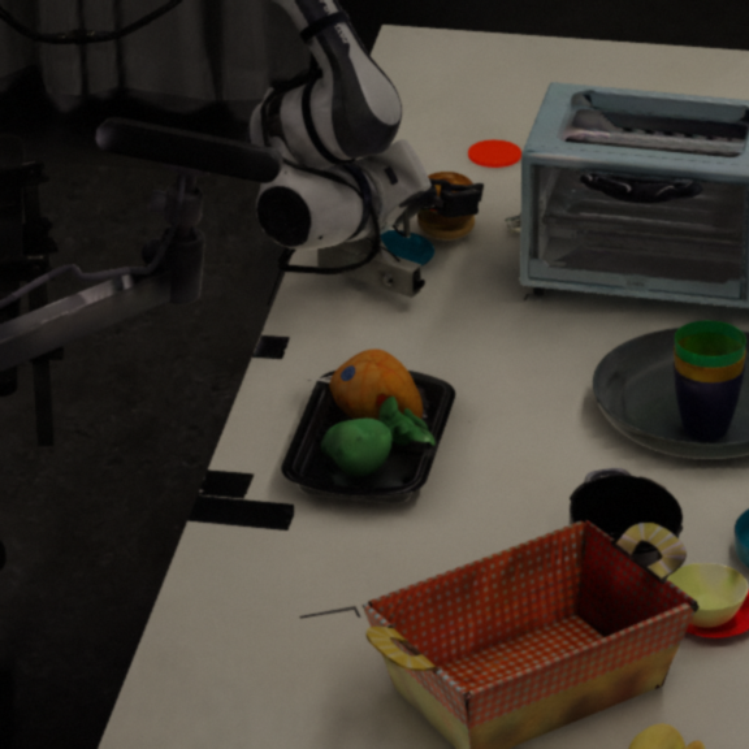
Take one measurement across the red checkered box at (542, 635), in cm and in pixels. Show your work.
Real span ≈ 28.5 cm
Edge pixels: (396, 690), (676, 585)
Apparent span = √((676 − 396)² + (690 − 585)²) = 299 px
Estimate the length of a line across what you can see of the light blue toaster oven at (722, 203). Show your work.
Real span ≈ 24.9 cm
Edge pixels: (713, 304), (732, 98)
Apparent span = √((732 − 713)² + (304 − 98)²) = 207 px
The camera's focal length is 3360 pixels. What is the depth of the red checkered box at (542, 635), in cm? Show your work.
Depth = focal length × real span ÷ apparent span = 3360 × 28.5 ÷ 299 = 320.3 cm
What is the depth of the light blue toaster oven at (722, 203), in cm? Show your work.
Depth = focal length × real span ÷ apparent span = 3360 × 24.9 ÷ 207 = 404.2 cm
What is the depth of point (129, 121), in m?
3.156
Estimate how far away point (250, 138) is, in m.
3.743
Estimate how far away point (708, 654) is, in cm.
329.9
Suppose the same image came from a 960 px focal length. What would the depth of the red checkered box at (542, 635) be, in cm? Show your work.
Depth = focal length × real span ÷ apparent span = 960 × 28.5 ÷ 299 = 91.5 cm
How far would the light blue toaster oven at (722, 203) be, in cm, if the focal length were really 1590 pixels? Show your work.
Depth = focal length × real span ÷ apparent span = 1590 × 24.9 ÷ 207 = 191.3 cm
